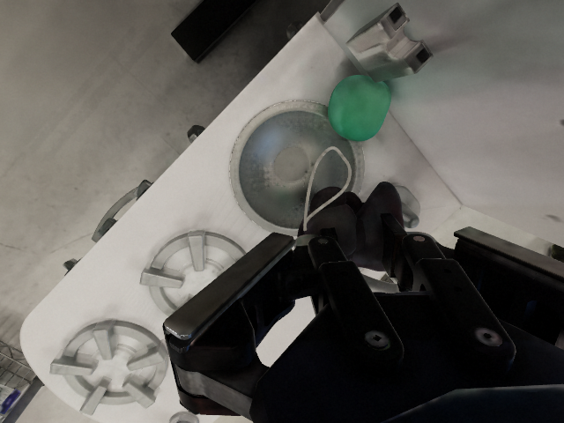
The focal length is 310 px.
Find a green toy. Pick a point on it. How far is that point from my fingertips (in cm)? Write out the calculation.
Where the fingertips would meet: pixel (349, 224), depth: about 17.2 cm
Green toy: pixel (358, 111), depth: about 30.0 cm
Ahead = object depth - fingertip depth = 30.0 - 17.2 = 12.8 cm
Right of the fingertips: about 3.6 cm
Down from the fingertips: about -10.4 cm
Distance = sqrt(ahead^2 + right^2 + down^2) = sqrt(12.8^2 + 3.6^2 + (-10.4)^2) = 16.9 cm
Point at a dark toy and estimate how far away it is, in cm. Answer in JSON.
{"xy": [359, 226], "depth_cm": 15.2}
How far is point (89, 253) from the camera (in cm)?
37.1
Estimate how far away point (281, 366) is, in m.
0.075
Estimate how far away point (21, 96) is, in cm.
69.9
